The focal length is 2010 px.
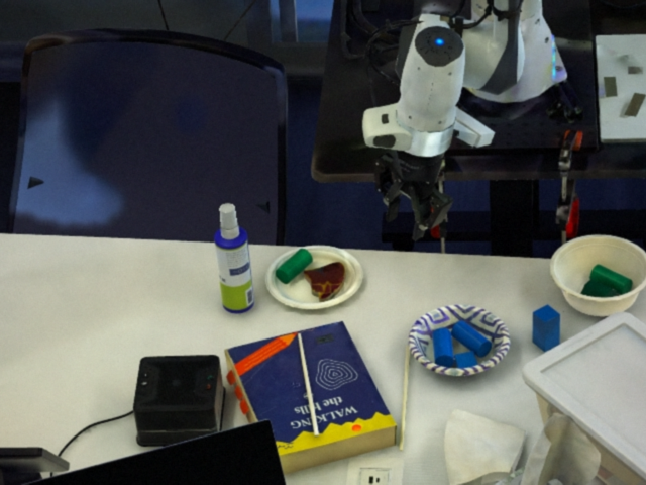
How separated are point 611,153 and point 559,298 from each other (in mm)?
243

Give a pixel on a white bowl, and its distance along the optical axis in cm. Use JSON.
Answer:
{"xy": [590, 252], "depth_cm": 312.3}

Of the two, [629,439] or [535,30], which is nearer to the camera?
[629,439]

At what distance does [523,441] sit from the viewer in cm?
285.9

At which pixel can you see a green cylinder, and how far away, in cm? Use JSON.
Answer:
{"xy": [288, 275], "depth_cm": 315.0}

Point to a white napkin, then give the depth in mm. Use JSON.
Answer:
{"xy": [493, 453], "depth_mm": 2811}

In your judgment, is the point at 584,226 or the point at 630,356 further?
the point at 584,226

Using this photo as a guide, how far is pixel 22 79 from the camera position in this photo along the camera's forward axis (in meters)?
3.405

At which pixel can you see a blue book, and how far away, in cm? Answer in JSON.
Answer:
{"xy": [338, 416], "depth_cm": 287.3}

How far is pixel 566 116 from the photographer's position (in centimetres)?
318.9

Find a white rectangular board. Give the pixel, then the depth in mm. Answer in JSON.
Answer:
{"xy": [645, 79], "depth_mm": 3266}

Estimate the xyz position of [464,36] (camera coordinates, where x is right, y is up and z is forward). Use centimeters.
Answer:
(20.4, 29.5, 289.3)

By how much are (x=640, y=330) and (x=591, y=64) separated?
0.619 metres

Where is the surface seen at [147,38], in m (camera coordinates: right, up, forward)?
(-0.295, 0.342, 3.387)

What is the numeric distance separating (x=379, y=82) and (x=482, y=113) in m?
0.207

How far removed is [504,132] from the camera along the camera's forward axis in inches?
125.09

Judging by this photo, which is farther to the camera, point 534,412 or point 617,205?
point 617,205

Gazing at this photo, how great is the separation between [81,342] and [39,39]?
0.583m

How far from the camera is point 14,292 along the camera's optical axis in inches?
125.97

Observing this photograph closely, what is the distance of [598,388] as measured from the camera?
2.773 meters

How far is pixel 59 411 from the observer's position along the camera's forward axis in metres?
2.980

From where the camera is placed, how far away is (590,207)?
4467 mm
